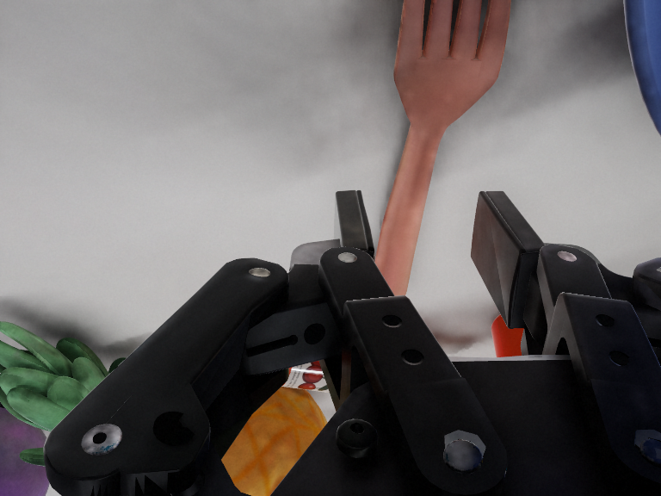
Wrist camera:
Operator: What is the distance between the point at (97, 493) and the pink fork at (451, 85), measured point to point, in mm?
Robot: About 115 mm
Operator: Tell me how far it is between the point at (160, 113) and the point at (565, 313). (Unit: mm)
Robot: About 121 mm
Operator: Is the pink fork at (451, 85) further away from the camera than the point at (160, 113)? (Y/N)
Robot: N
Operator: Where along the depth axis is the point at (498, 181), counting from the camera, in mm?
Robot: About 194 mm
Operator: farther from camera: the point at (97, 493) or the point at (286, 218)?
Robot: The point at (286, 218)
